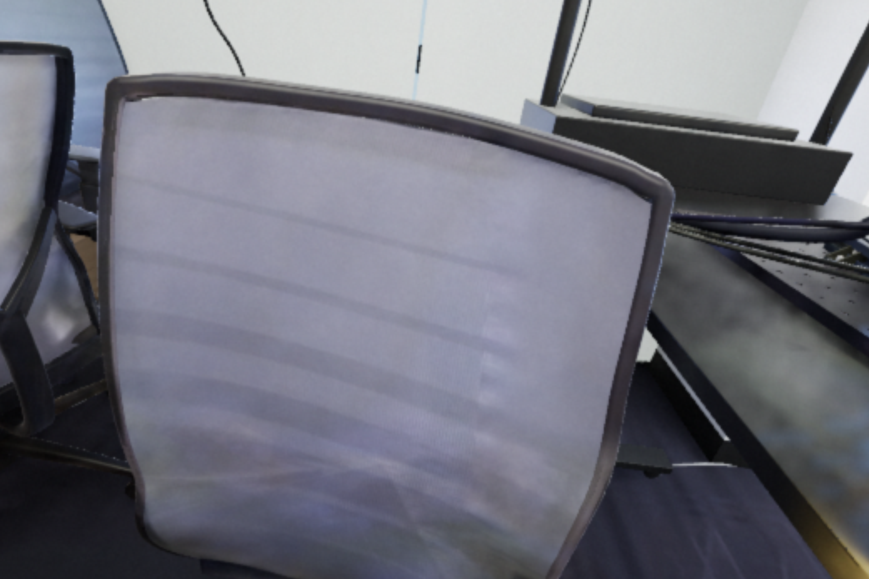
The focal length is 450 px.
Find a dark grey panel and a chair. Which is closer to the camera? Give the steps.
Dark grey panel: pixel (627, 110), depth ≈ 76.4 cm
Chair: pixel (321, 264), depth ≈ 39.6 cm
Compare the depths: 39.6 < 76.4
Closer to the camera: chair
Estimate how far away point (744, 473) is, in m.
1.427
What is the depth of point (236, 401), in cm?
40.9
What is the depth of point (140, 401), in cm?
39.7
